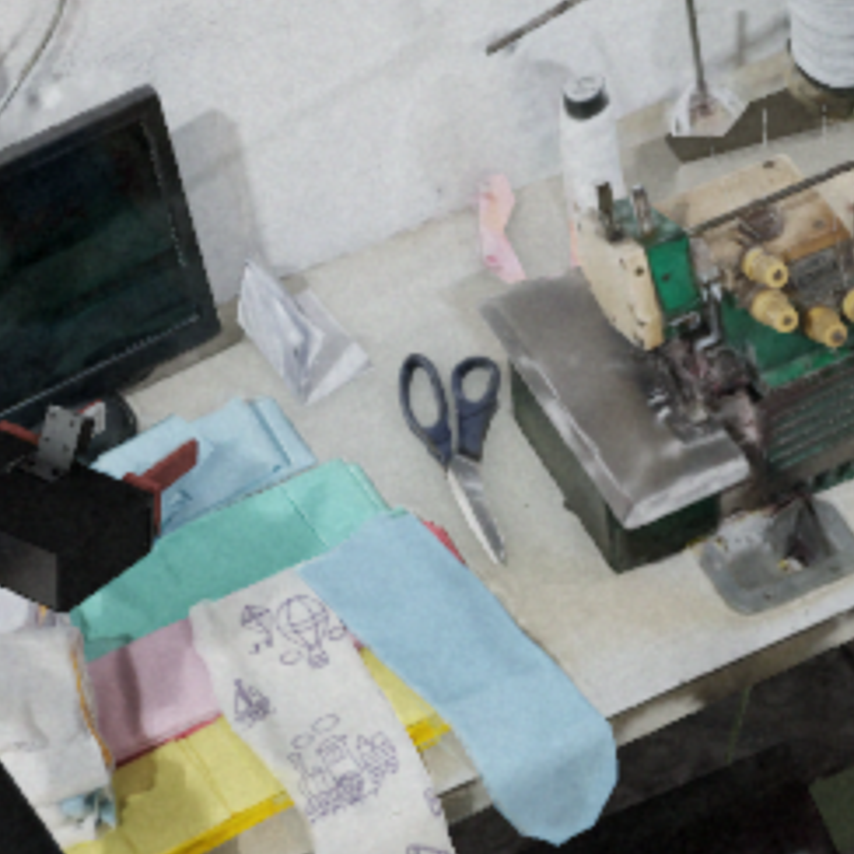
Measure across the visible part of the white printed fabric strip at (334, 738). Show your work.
True size ~ 9.7 cm
Edges: (273, 775), (391, 705)
Apparent size = sqrt((391 - 273)**2 + (775 - 705)**2) = 137 px
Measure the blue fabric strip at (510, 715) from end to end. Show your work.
True size ~ 27.8 cm
Edges: (352, 532), (598, 817)
Apparent size = sqrt((598 - 352)**2 + (817 - 532)**2) = 376 px
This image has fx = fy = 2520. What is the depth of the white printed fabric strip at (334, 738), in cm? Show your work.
Distance from the camera = focal length * true size / apparent size = 2520 * 9.7 / 137 = 178.4 cm
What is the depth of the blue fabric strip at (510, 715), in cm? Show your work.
Distance from the camera = focal length * true size / apparent size = 2520 * 27.8 / 376 = 186.3 cm
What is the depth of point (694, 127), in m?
2.099
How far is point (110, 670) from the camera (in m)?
1.800
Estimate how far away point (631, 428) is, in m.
1.795
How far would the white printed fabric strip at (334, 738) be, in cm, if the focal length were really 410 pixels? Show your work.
Distance from the camera = focal length * true size / apparent size = 410 * 9.7 / 137 = 29.0 cm
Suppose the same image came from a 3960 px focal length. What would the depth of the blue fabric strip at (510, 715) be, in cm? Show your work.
Distance from the camera = focal length * true size / apparent size = 3960 * 27.8 / 376 = 292.8 cm
